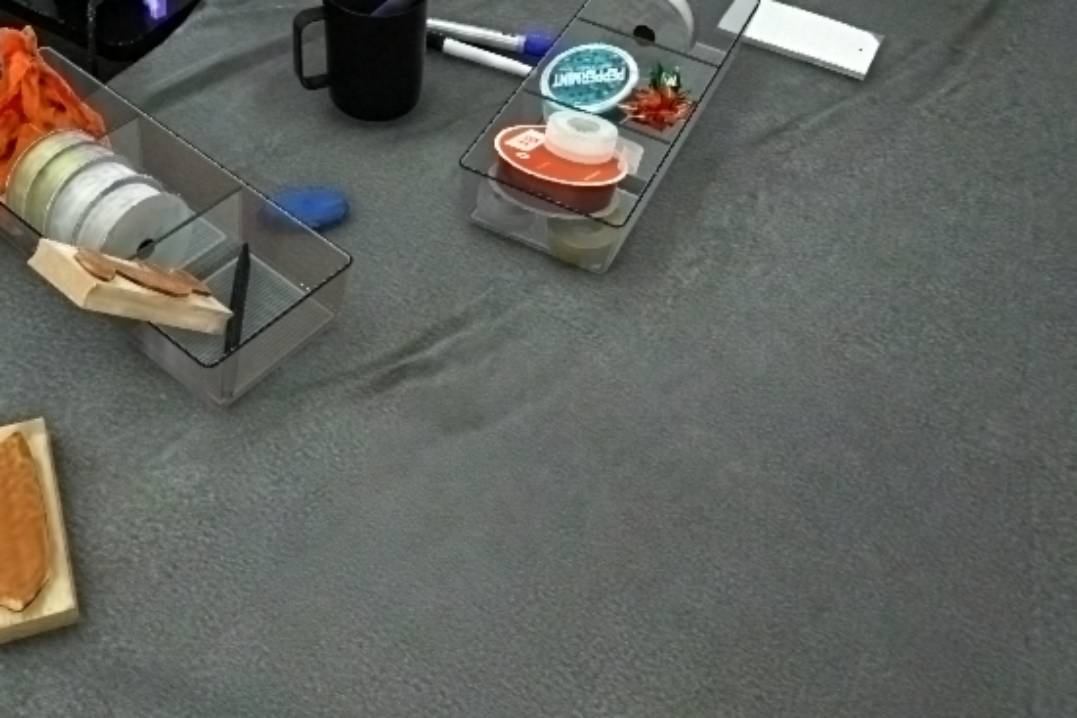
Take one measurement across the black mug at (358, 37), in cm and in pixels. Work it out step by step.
Real span ≈ 10.3 cm
Edge pixels: (293, 33), (425, 43)
Apparent span = √((425 - 293)² + (43 - 33)²) = 132 px
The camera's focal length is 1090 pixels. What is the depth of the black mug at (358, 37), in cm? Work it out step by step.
Depth = focal length × real span / apparent span = 1090 × 10.3 / 132 = 85.1 cm
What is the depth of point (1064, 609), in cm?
65.2
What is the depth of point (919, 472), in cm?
70.8
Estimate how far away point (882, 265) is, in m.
0.826
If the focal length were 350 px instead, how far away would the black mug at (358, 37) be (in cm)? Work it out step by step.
Depth = focal length × real span / apparent span = 350 × 10.3 / 132 = 27.3 cm
